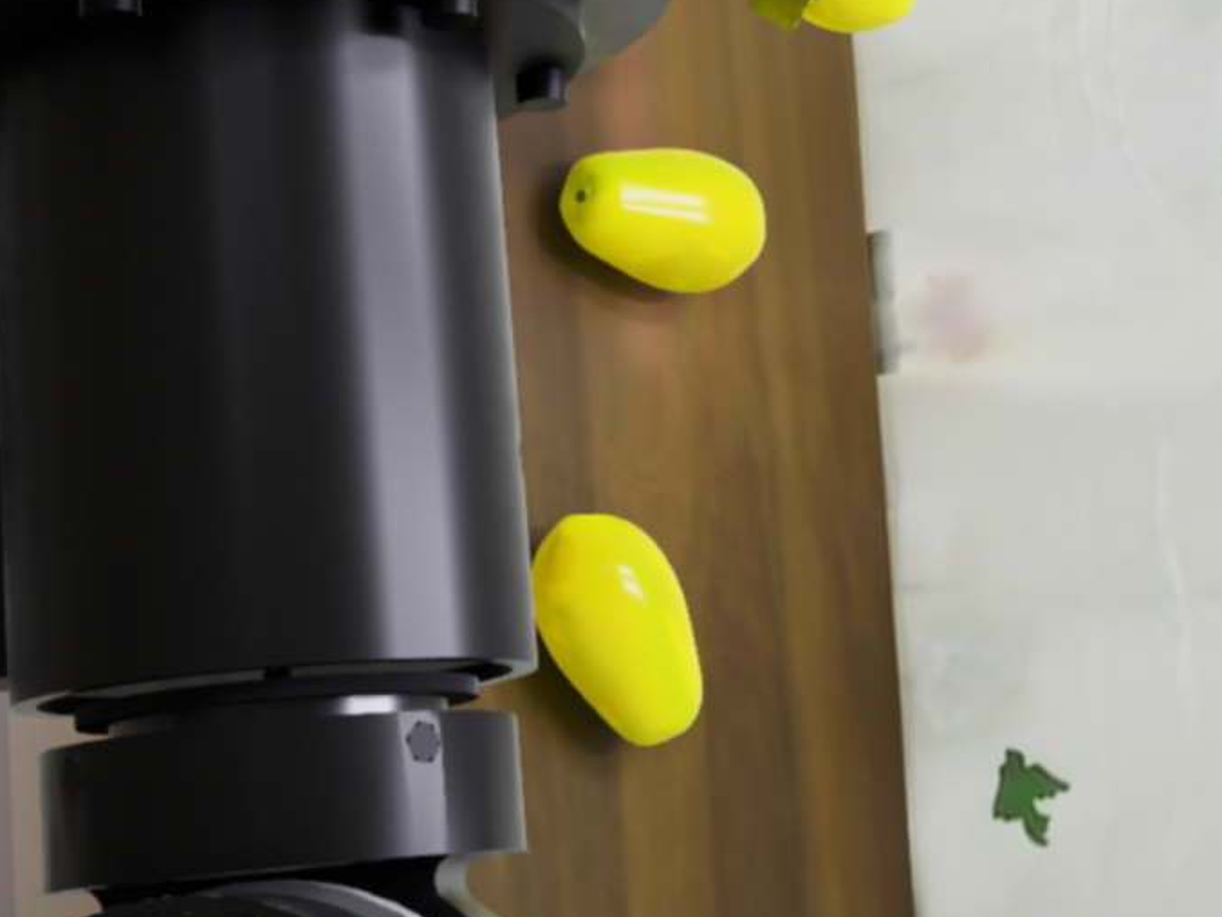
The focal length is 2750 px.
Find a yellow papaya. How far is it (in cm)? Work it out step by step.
Location: (582, 607)
Opposite edges: (564, 518), (673, 736)
Size in pixels = √((673 − 564)² + (736 − 518)²) = 244 px
Physical size ≈ 11.1 cm
Depth = focal length × physical size ÷ size in pixels = 2750 × 11.1 ÷ 244 = 125.1 cm
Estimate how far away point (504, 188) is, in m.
1.296
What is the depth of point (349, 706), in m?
0.468
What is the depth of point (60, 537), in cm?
46.3
